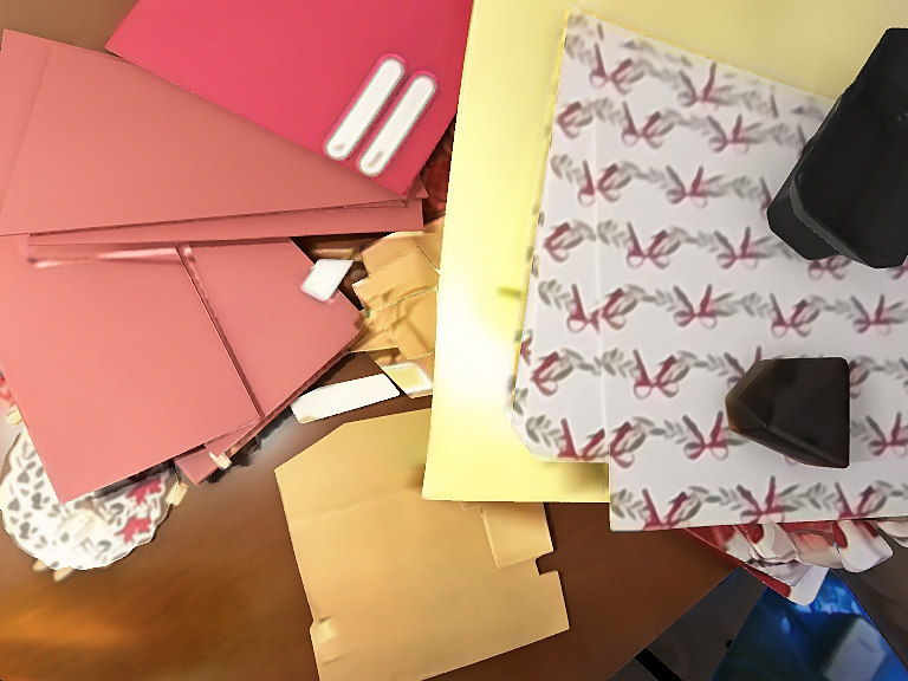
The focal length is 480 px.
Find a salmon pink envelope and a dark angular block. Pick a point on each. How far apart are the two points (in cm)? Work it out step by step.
Salmon pink envelope: at (224, 231), depth ≈ 22.2 cm
Dark angular block: at (795, 425), depth ≈ 17.6 cm
Offset in the image plane ≈ 24.6 cm
Depth offset = 22.2 - 17.6 = 4.6 cm
Straight-line distance = √(offset in the image plane² + depth offset²) = √(24.6² + 4.6²) = 25.0 cm
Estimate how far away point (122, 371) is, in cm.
22.6
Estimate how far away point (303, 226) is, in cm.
23.3
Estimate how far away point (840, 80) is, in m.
0.23
